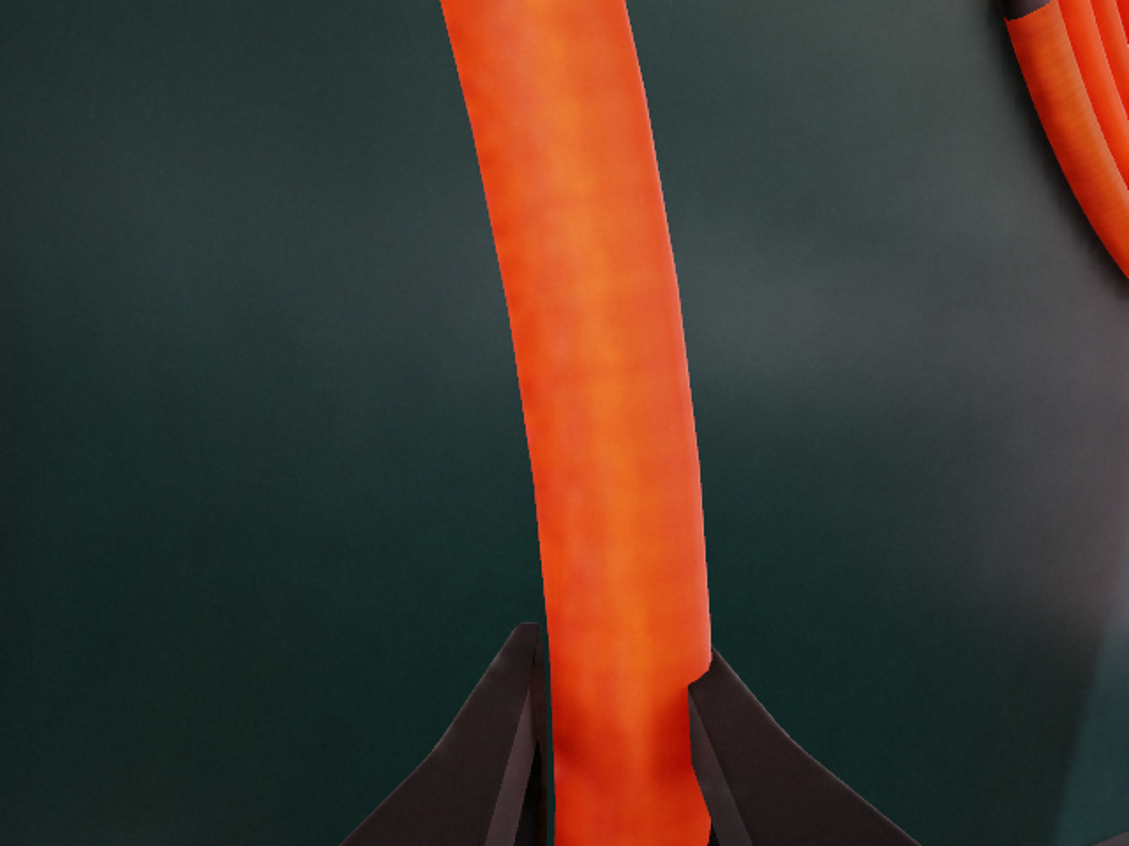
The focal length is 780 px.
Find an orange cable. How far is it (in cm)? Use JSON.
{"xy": [637, 779], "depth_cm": 8.3}
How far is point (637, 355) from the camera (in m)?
0.078
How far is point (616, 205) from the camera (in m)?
0.077
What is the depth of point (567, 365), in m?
0.079
